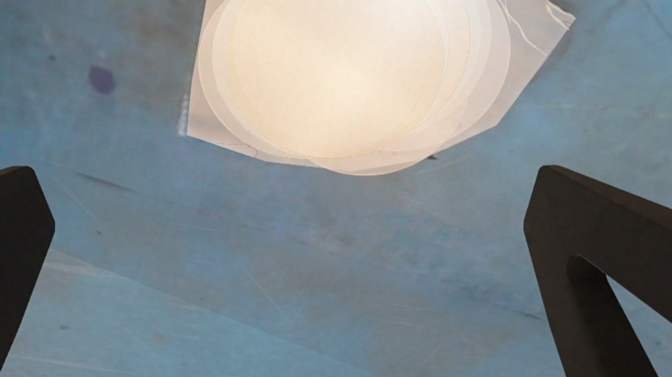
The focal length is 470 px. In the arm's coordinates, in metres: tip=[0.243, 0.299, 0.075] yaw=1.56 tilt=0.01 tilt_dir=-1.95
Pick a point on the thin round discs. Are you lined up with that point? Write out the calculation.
Thin round discs: pixel (356, 32)
Going straight down, the gripper lands at: (305, 45)
Error right in the picture ≈ 0.015 m
Error up in the picture ≈ 0.003 m
Picture right, in the arm's axes = (cos(yaw), sin(yaw)) = (cos(1.56), sin(1.56)) = (0.011, 1.000)
Picture up, in the arm's axes = (-sin(yaw), cos(yaw)) = (-1.000, 0.011)
Move = error right · picture right + error up · picture up = 0.015 · (0.011, 1.000) + 0.003 · (-1.000, 0.011) = (-0.003, 0.015) m
New position = tip + move = (0.243, 0.299) + (-0.003, 0.015) = (0.240, 0.314) m
Distance to move = √((-0.003)² + 0.015²) = 0.015 m
Lined up (within 0.02 m)? 0.015 < 0.02, so yes
